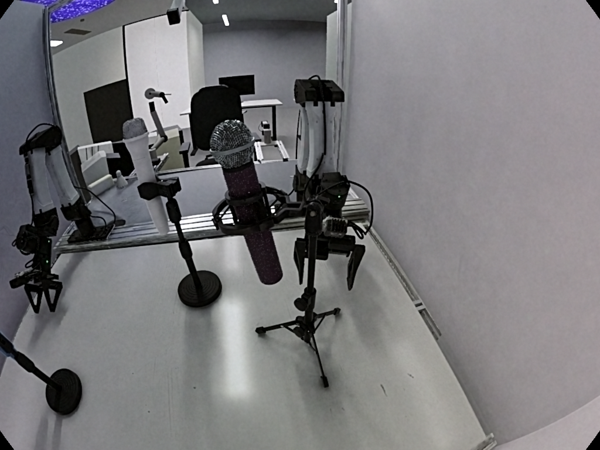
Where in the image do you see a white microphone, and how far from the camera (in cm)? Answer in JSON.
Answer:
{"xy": [132, 132], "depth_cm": 33.0}

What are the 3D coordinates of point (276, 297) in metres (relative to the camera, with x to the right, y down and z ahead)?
(-0.054, 0.165, 0.550)

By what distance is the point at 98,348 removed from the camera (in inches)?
15.04

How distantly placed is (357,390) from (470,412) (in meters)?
0.233

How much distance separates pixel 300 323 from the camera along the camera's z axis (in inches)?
16.21

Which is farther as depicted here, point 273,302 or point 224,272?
point 224,272

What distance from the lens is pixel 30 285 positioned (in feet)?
1.279

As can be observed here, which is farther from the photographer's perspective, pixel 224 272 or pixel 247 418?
pixel 224 272

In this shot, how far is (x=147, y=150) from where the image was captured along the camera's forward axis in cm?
37.2

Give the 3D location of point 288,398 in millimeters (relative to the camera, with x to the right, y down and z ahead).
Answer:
(-20, 297, 359)

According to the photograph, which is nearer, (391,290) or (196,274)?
(196,274)

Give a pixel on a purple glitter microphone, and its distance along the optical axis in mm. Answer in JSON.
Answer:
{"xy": [244, 180], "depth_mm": 269}

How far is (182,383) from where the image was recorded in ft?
1.190

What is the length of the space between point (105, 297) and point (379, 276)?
2.377ft

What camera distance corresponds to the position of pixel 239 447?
277mm

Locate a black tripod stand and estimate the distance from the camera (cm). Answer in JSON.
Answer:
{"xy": [309, 300], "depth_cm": 36.1}

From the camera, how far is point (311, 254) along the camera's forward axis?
1.041 feet

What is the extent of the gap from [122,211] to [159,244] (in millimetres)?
328

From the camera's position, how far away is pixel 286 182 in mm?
1028

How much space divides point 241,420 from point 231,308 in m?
0.250
